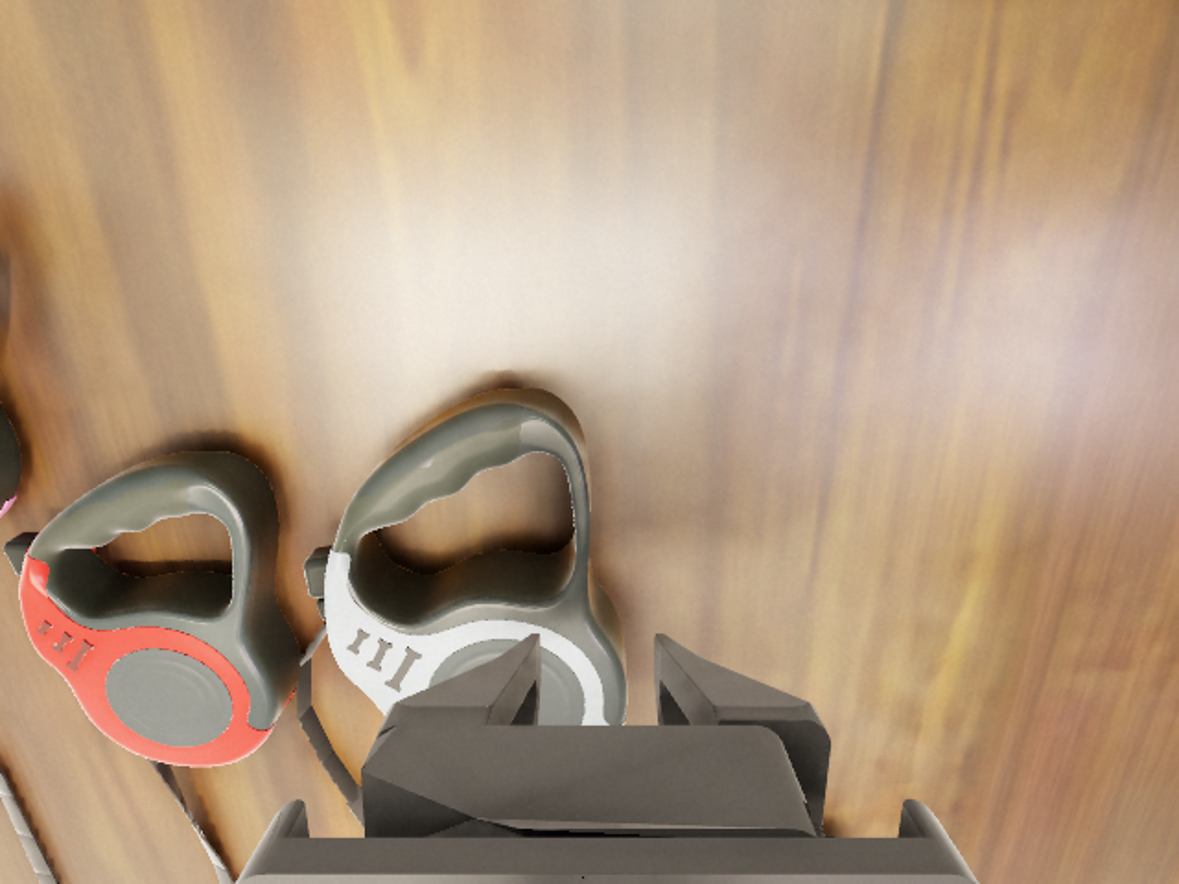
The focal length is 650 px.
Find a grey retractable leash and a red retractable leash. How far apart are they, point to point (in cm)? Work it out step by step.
Grey retractable leash: at (369, 625), depth ≈ 22.3 cm
Red retractable leash: at (104, 632), depth ≈ 23.0 cm
Difference in the image plane ≈ 9.7 cm
Depth difference = 23.0 − 22.3 = 0.7 cm
Straight-line distance = √(difference in the image plane² + depth difference²) = √(9.7² + 0.7²) = 9.7 cm
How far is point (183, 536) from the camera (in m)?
0.253
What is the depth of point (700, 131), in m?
0.201
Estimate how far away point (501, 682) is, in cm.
13.4
